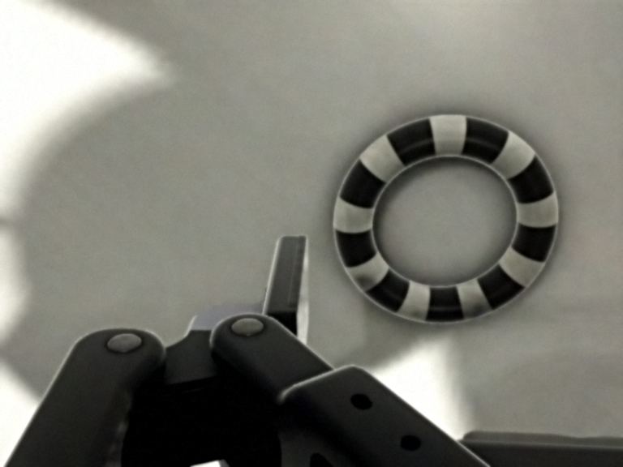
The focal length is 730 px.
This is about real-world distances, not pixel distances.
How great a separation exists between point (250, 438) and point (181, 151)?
10.4 cm

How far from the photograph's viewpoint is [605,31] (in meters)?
0.18

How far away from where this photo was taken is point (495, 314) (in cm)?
21.7

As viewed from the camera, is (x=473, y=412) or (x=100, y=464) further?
(x=473, y=412)

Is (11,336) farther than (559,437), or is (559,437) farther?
(11,336)

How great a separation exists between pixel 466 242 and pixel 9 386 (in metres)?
0.15

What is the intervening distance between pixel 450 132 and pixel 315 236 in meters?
0.05

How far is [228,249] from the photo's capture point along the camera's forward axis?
21.2 cm

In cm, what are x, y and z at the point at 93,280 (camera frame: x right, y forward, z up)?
(-6.5, 21.8, -1.4)

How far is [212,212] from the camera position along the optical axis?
20.8 cm

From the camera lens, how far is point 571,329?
0.22 meters

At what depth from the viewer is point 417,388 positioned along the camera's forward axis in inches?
8.99

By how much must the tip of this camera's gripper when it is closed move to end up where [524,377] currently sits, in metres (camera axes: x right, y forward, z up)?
(0.026, 0.056, -0.037)

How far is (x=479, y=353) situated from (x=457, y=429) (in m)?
0.03

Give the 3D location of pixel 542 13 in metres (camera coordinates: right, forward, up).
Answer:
(0.058, 0.183, 0.055)

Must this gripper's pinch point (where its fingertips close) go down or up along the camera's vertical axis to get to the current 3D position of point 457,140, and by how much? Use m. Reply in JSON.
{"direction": "up", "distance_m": 0.031}

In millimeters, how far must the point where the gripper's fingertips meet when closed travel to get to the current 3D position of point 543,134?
48

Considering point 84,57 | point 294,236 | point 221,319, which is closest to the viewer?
point 221,319

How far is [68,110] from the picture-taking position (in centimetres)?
19.8

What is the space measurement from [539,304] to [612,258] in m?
0.02

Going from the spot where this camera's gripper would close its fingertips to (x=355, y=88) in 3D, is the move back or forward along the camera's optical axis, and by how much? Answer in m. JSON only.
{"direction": "forward", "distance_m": 0.023}

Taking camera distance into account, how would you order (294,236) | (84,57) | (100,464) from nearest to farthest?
(100,464) → (294,236) → (84,57)

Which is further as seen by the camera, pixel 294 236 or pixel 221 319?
pixel 294 236

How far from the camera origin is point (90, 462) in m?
0.09

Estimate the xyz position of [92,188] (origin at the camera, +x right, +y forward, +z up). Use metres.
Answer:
(-0.062, 0.206, 0.013)

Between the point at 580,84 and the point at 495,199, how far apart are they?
0.122 ft

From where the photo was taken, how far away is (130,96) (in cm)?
19.5
